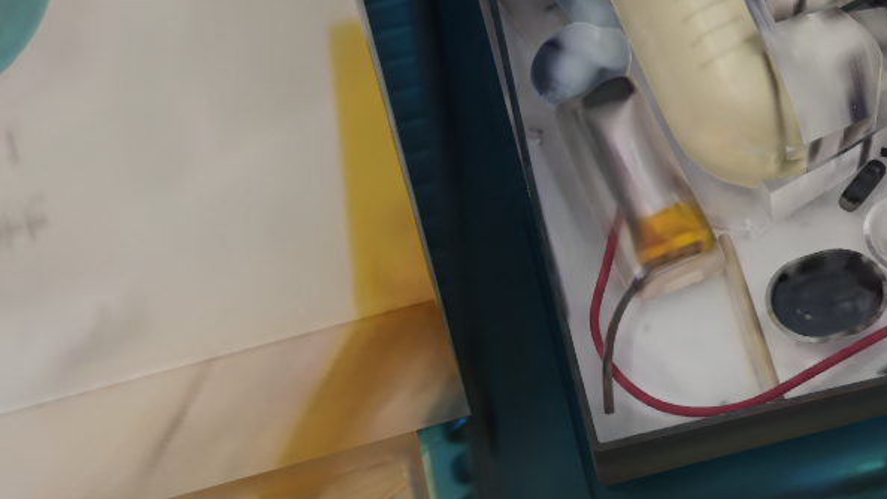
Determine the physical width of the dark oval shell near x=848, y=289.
2cm
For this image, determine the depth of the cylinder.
31cm
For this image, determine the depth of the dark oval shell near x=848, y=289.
30cm
